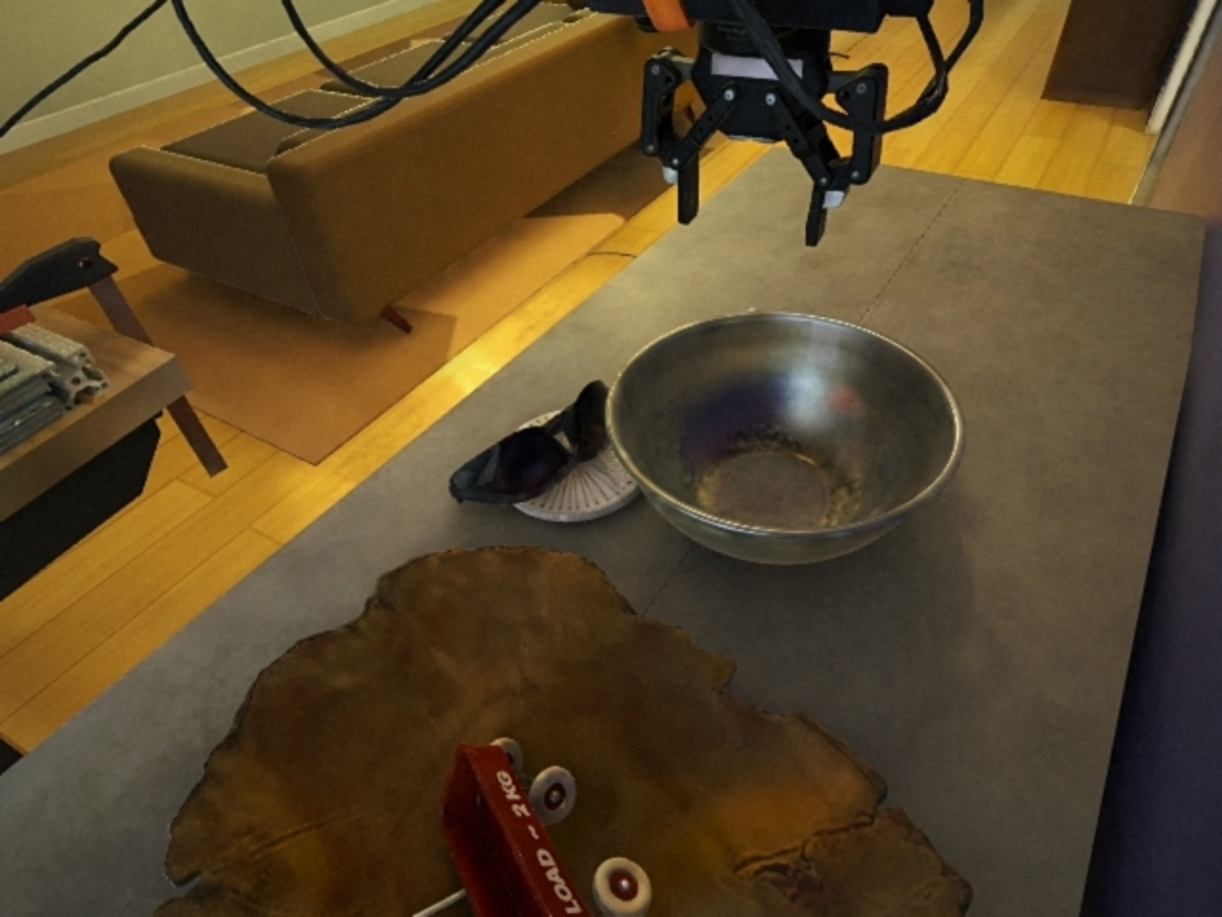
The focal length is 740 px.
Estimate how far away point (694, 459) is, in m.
0.488
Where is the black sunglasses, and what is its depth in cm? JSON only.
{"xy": [512, 470], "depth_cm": 45.8}
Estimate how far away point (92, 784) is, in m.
0.358
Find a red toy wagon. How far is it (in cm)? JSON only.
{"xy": [478, 830], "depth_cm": 31.0}
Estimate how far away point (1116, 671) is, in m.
0.365
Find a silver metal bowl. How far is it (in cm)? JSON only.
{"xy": [757, 442], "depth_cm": 50.0}
